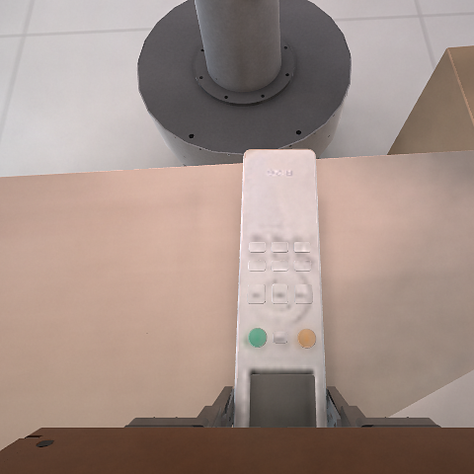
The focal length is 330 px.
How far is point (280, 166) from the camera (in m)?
0.210
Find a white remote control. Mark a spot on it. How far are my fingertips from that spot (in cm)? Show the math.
Where the fingertips would meet: pixel (279, 402), depth ≈ 18.1 cm
White remote control: pixel (283, 279), depth ≈ 18.6 cm
Forward = object depth − fingertip depth = 18.6 − 18.1 = 0.5 cm
Right of the fingertips ≈ 0.2 cm
Down from the fingertips ≈ -6.6 cm
Distance = √(forward² + right² + down²) = √(0.5² + 0.2² + (-6.6)²) = 6.6 cm
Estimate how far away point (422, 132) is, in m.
0.735
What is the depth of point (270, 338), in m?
0.176
